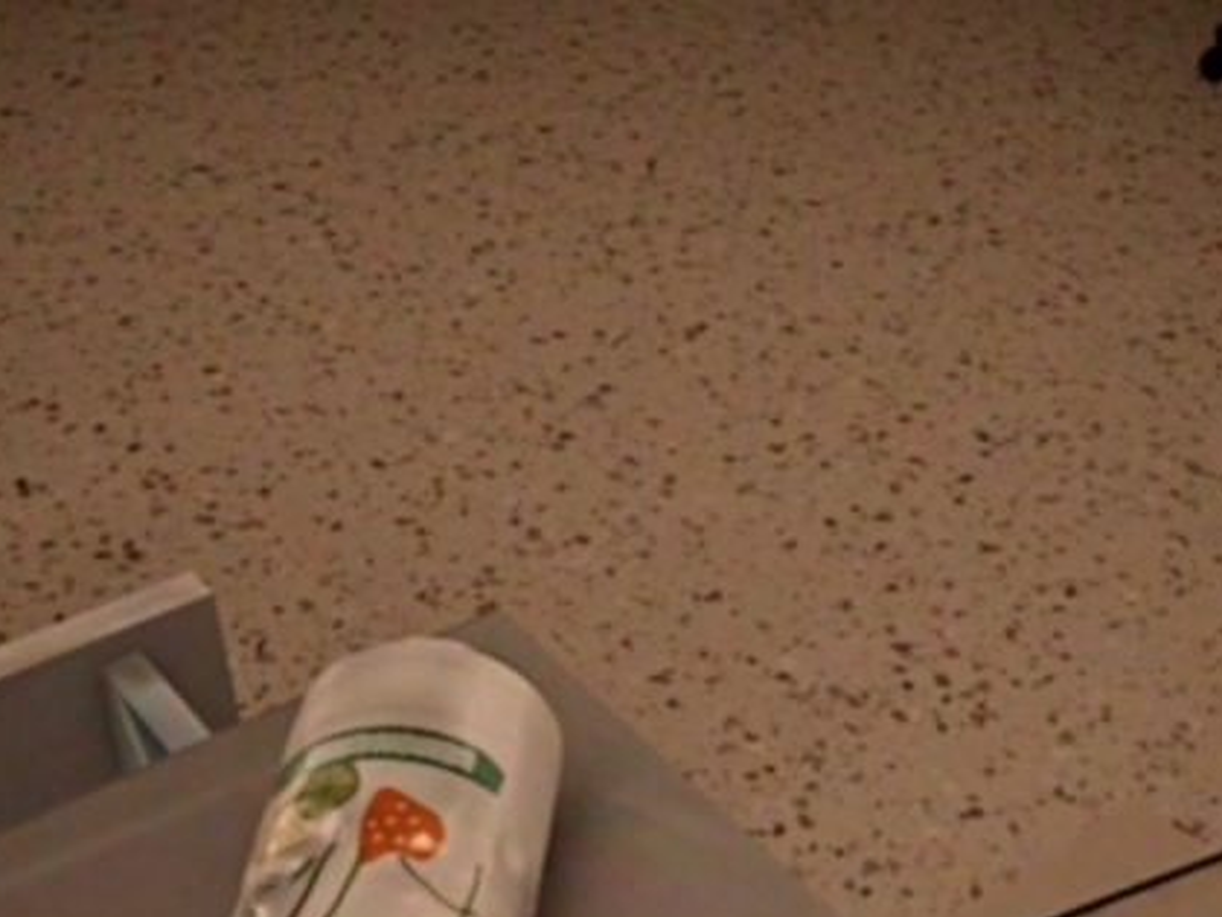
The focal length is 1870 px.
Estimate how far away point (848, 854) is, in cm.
164.9
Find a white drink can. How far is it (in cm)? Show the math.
Pixel: (365, 775)
Endpoints: (258, 832), (538, 882)
Apparent size = √((538 − 258)² + (882 − 832)²) = 284 px
Physical size ≈ 6.3 cm
Depth = focal length × physical size ÷ apparent size = 1870 × 6.3 ÷ 284 = 41.5 cm
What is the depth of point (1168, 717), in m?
1.819
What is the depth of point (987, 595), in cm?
195.3
